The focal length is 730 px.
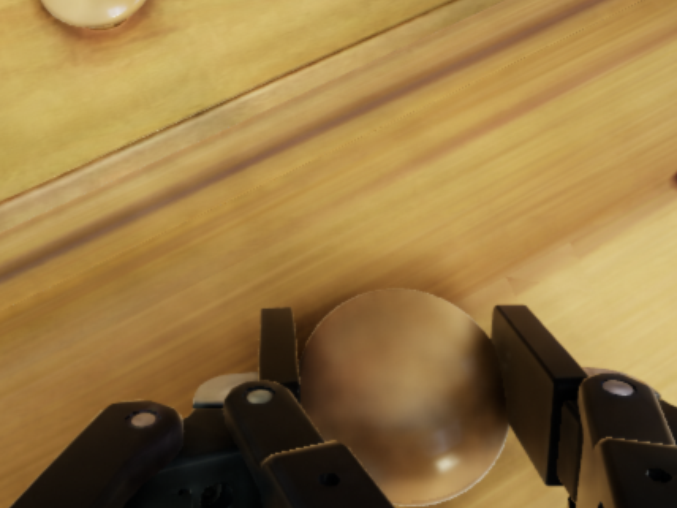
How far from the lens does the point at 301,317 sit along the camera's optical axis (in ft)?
0.60

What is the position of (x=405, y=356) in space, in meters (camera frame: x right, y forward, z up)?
(0.014, 0.159, -0.022)

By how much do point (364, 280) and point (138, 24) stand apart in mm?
178

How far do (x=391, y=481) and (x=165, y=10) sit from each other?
0.23 meters

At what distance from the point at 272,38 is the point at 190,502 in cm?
22.9

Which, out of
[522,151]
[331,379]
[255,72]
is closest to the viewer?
[331,379]

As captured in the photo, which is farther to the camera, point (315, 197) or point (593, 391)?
point (315, 197)

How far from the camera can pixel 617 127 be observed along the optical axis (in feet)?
0.70

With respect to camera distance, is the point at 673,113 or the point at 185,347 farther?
the point at 673,113

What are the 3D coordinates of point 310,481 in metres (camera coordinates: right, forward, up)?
(-0.004, 0.093, -0.028)

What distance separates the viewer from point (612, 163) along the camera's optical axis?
209mm

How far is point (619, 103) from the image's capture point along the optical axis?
0.22m

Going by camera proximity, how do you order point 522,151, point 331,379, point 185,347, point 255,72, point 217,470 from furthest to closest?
point 255,72
point 522,151
point 185,347
point 331,379
point 217,470

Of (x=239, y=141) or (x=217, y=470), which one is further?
(x=239, y=141)

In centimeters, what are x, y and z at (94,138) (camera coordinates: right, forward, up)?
(-9.6, 27.8, 4.5)

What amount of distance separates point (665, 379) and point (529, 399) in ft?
0.18

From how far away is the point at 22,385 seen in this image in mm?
172

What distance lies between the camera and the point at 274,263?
0.622 ft

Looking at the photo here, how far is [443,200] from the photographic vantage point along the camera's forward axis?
201 mm

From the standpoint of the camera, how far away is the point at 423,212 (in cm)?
19.9

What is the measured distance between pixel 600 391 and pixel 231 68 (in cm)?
21.5

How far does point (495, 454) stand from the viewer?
15.8cm

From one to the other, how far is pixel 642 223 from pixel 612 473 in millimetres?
119
